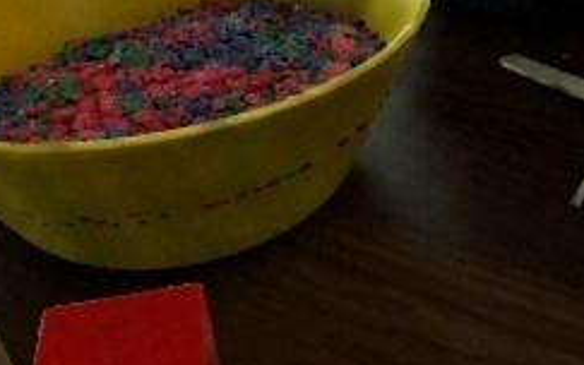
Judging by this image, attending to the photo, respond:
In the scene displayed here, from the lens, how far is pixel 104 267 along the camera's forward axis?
0.811 ft

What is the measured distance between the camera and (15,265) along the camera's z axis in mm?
253

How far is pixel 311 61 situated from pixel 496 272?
0.09 meters

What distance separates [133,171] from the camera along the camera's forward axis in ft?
0.62

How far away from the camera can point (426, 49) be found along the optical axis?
0.34m

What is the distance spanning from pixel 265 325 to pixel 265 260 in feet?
0.09

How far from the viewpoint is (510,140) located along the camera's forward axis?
279 millimetres

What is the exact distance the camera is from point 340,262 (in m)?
0.24

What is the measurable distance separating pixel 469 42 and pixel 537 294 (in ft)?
0.53

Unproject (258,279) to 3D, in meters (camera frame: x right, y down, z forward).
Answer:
(-0.010, 0.029, 0.235)

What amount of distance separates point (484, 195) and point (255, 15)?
116 mm

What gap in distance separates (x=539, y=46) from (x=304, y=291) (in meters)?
0.18

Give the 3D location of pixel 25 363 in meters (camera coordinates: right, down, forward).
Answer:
(-0.071, 0.048, 0.219)

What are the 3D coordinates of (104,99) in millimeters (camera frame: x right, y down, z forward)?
(-61, -27, 261)

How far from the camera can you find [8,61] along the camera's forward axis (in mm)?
296

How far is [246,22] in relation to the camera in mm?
306

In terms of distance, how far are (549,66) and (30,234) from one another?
0.21 metres

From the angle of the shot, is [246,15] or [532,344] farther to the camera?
[246,15]

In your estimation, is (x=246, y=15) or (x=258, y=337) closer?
(x=258, y=337)

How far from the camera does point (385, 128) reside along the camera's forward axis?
0.966ft
